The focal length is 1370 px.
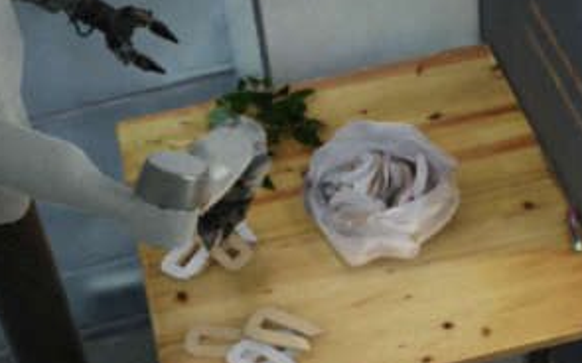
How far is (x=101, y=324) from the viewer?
3.256 m

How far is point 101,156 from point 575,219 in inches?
40.90

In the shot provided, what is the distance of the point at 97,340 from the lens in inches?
129.93

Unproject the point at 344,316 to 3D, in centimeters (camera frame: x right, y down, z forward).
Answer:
(9.1, 23.0, 233.6)

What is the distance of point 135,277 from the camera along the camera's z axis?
10.470ft

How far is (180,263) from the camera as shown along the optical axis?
246.5 cm

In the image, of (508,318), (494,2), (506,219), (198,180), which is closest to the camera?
(198,180)

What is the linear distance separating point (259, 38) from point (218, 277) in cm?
57.5

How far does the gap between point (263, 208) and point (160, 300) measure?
0.277m

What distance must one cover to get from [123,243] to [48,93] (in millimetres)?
468

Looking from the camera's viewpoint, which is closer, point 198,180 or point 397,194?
point 198,180

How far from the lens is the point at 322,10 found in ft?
9.061

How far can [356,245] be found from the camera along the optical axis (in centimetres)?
238.7

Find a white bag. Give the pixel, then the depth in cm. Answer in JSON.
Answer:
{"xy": [436, 208], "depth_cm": 239.4}

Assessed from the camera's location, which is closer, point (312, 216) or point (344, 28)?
point (312, 216)

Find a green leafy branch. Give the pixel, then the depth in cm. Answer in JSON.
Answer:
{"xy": [285, 117], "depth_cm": 269.0}

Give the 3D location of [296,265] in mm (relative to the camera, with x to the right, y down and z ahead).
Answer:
(11, 149, 2434)

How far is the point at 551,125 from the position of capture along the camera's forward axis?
2504 mm

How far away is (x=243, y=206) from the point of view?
2255 mm
